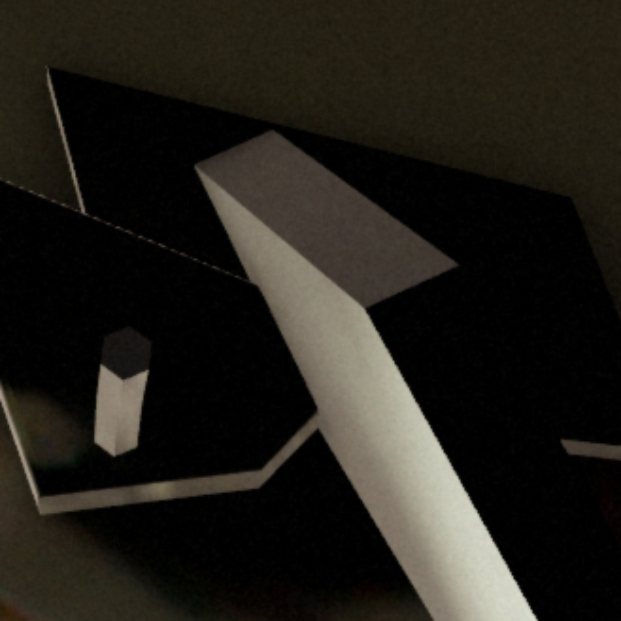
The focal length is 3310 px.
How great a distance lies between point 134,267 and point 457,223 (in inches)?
4.46

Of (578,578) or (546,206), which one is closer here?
(578,578)

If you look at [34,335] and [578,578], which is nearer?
[578,578]

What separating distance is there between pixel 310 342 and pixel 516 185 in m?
0.120

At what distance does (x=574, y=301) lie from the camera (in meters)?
1.138

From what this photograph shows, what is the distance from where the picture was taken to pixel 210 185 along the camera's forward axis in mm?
1127

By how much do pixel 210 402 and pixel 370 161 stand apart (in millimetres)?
105

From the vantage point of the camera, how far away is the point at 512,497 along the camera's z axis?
0.913m

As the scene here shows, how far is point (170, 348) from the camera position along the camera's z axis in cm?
111.4

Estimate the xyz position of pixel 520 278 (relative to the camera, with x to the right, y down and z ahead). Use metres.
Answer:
(0.072, -0.011, 1.139)

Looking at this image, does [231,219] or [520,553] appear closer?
[520,553]

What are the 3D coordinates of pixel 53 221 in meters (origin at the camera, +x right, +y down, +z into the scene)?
(-0.087, -0.030, 1.123)

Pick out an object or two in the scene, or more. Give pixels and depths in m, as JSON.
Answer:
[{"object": "dark slab", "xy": [446, 399], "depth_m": 0.928}, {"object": "black slab", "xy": [133, 419], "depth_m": 1.035}]

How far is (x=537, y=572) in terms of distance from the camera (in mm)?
902

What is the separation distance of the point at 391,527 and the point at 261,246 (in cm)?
10.0

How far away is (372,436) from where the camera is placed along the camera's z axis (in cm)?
102.8

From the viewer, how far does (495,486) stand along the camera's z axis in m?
0.915

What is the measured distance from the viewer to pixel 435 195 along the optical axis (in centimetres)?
114.5
